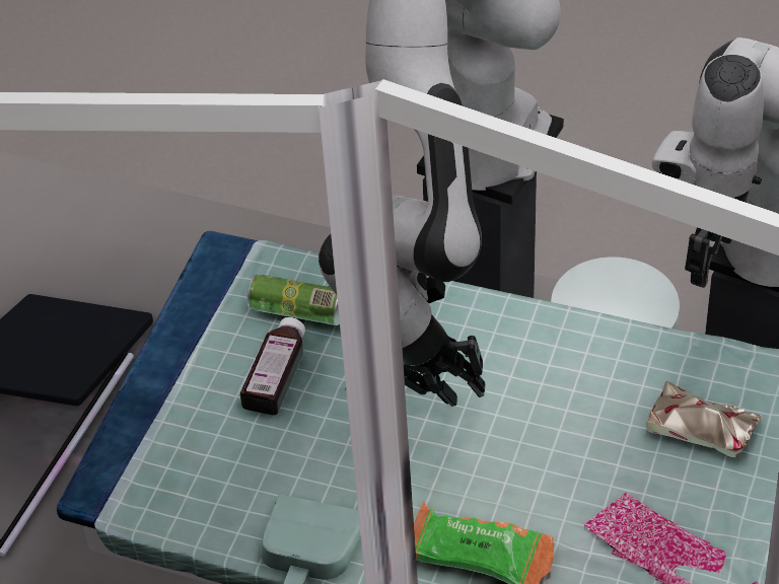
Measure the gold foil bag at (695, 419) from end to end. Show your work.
Physical size ~ 14.5 cm
Edge pixels: (654, 405), (749, 439)
Apparent size = sqrt((749 - 654)**2 + (439 - 405)**2) = 101 px
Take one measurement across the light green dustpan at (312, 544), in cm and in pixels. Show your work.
Physical size ~ 12.7 cm
Edge pixels: (263, 535), (353, 553)
Apparent size = sqrt((353 - 263)**2 + (553 - 535)**2) = 92 px
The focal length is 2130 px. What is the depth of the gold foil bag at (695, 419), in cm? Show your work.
Depth = focal length * physical size / apparent size = 2130 * 14.5 / 101 = 305.8 cm
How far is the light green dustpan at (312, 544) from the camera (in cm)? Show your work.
Depth = focal length * physical size / apparent size = 2130 * 12.7 / 92 = 294.0 cm
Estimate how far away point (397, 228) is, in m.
2.86
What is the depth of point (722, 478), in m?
3.02
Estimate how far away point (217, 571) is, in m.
2.97
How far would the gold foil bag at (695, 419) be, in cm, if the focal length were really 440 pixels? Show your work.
Depth = focal length * physical size / apparent size = 440 * 14.5 / 101 = 63.2 cm
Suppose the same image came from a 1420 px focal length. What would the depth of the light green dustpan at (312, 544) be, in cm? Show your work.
Depth = focal length * physical size / apparent size = 1420 * 12.7 / 92 = 196.0 cm
